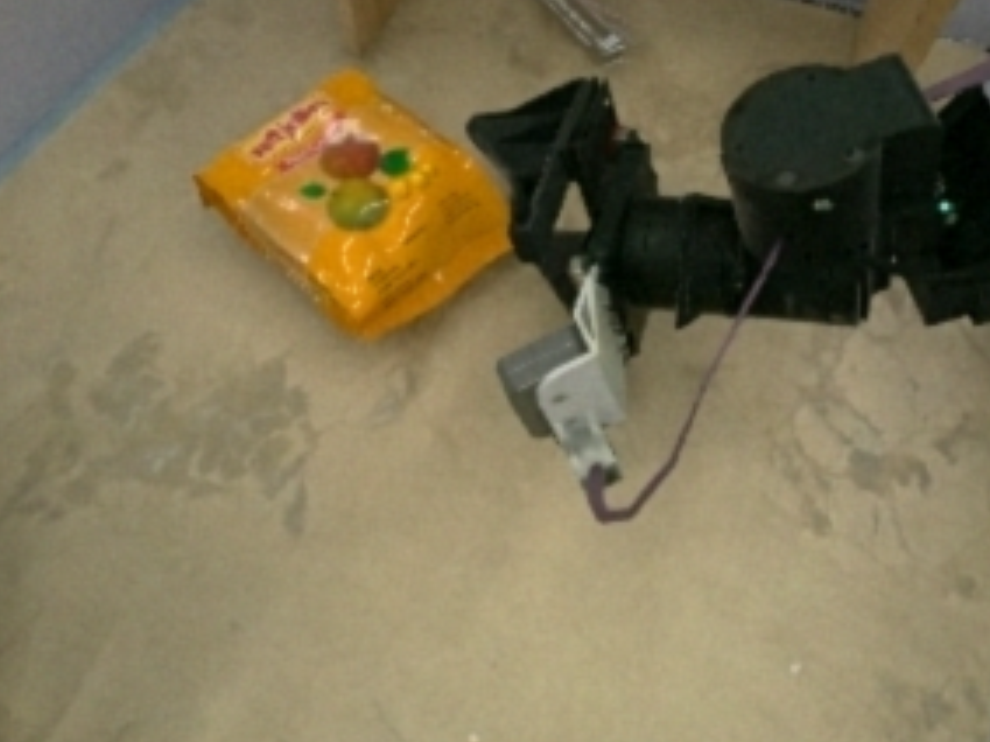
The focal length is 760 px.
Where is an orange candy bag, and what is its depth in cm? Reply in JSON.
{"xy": [330, 215], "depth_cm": 44.8}
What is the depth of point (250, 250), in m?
0.52
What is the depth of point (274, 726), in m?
0.37
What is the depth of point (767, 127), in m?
0.28
